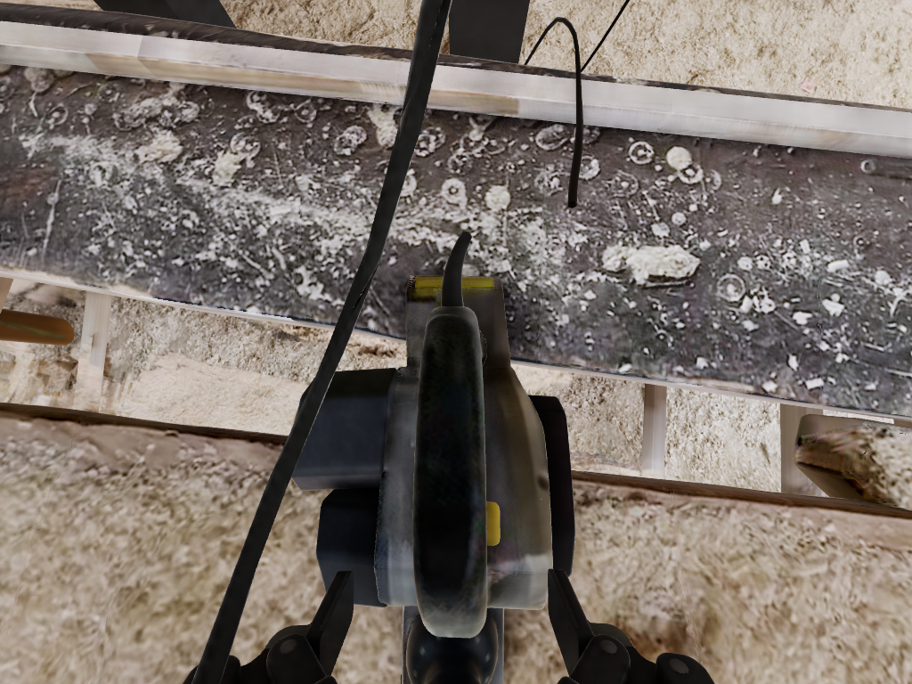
Which direction and how far sideways to align the fingertips with the thin pale wood strip at x=293, y=77? Use a full sentence. -> Compared with the fingertips, the thin pale wood strip at x=293, y=77 sits off to the side by 14.5 centimeters left.
how to center the jaws on the spot at pixel x=752, y=118? left or right, up or down, how much
Use a full sentence. -> Lining the jaws up with the spot at pixel x=752, y=118 requires a translation of 25.7 centimeters right and 30.5 centimeters up.
How far apart are the jaw tips and the spot at pixel x=661, y=558? Use a full sentence. -> The distance from the fingertips to the spot at pixel x=661, y=558 is 20.6 centimeters.
my fingertips and the spot at pixel x=492, y=616, less than 24 centimeters apart? -> yes
Quick check: fingertips to the thin pale wood strip at x=293, y=77, along the approach axis, how far? Use a full sentence. -> Projected onto the approach axis, the distance from the fingertips to the thin pale wood strip at x=293, y=77 comes to 13.6 centimeters.
From the fingertips, how far forward (along the gripper axis) is the spot at pixel x=752, y=118? Use a full sentence. -> In the gripper's forward direction, the gap from the tips to the spot at pixel x=752, y=118 measures 12.2 centimeters.
